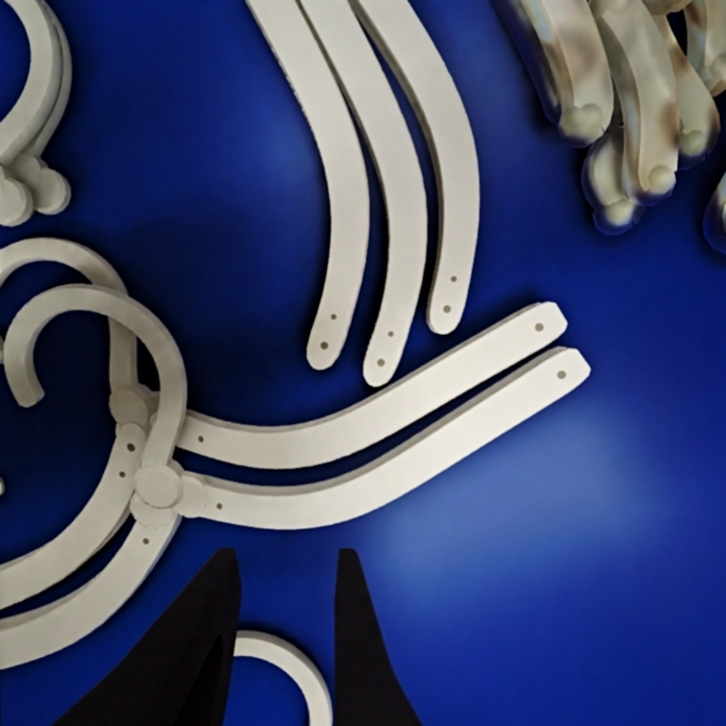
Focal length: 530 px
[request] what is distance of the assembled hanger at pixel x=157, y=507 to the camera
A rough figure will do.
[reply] About 6 in
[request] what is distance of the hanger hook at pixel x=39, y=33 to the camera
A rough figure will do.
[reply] About 6 in
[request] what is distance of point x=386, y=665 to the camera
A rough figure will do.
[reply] About 3 in
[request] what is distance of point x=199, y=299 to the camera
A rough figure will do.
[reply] About 6 in
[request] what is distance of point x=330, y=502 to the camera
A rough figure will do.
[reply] About 6 in
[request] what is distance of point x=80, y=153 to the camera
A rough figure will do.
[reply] About 6 in
